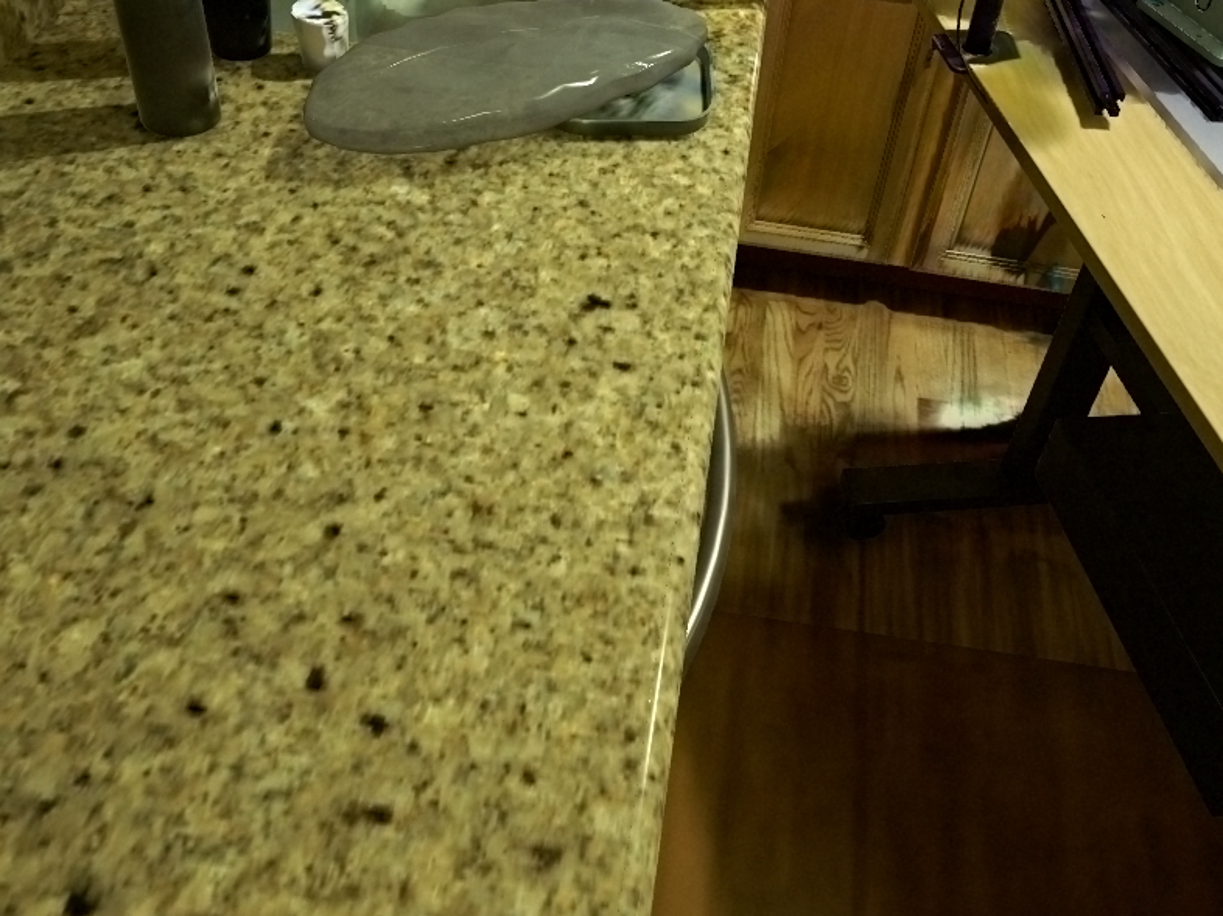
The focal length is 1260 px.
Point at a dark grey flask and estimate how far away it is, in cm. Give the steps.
Pixel: (157, 33)
Edge pixels: (118, 22), (202, 4)
Apparent span = √((202 − 118)² + (22 − 4)²) = 86 px
True span ≈ 6.2 cm
Depth = focal length × true span ÷ apparent span = 1260 × 6.2 ÷ 86 = 90.8 cm
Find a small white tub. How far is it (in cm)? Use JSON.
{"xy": [327, 41], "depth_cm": 106.5}
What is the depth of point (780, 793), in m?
1.67
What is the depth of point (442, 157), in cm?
102.0
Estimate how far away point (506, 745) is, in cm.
65.1
